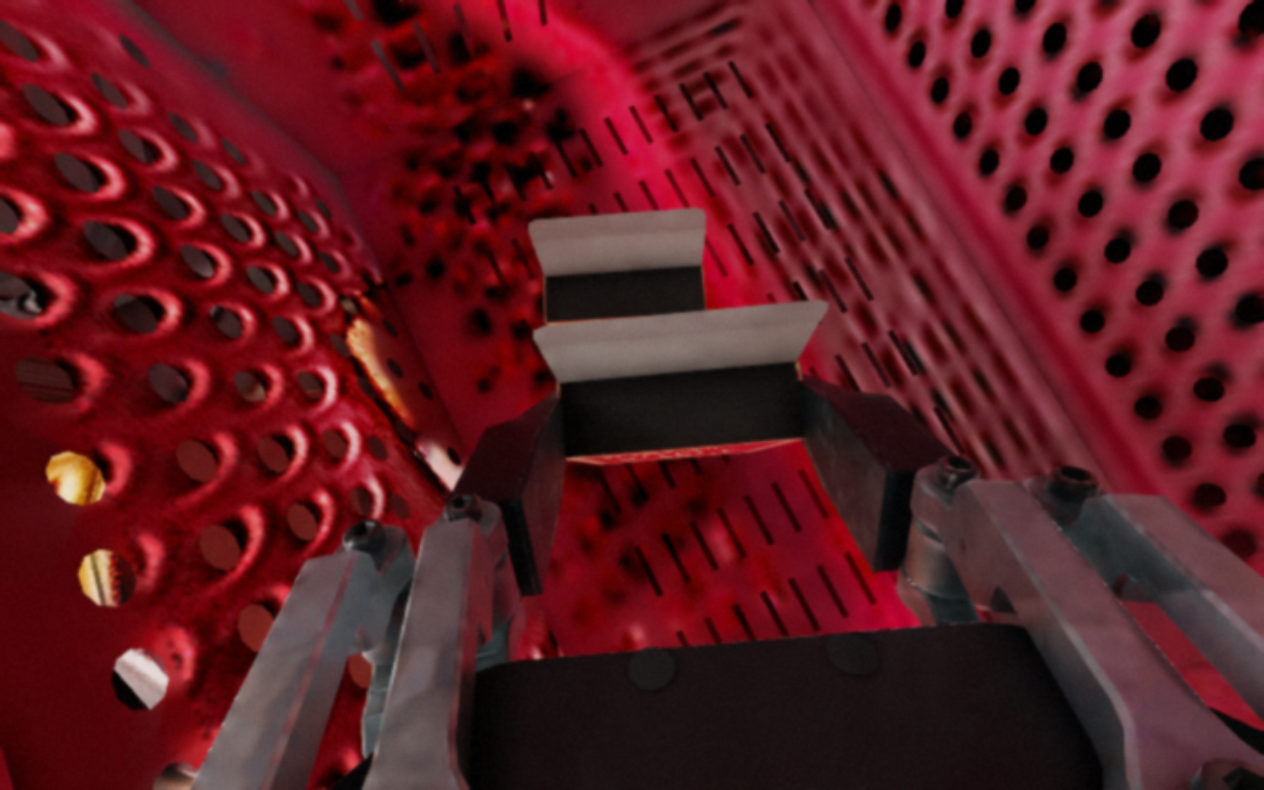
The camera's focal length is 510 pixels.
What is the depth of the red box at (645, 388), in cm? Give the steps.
Physical size ≈ 6.0 cm
Endpoints: (556, 397), (801, 374)
Size in pixels = √((801 − 556)² + (397 − 374)²) = 246 px
Distance = focal length × physical size / size in pixels = 510 × 6.0 / 246 = 12.4 cm
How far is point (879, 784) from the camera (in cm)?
3.9
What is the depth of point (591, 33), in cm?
27.6
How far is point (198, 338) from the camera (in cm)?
14.9
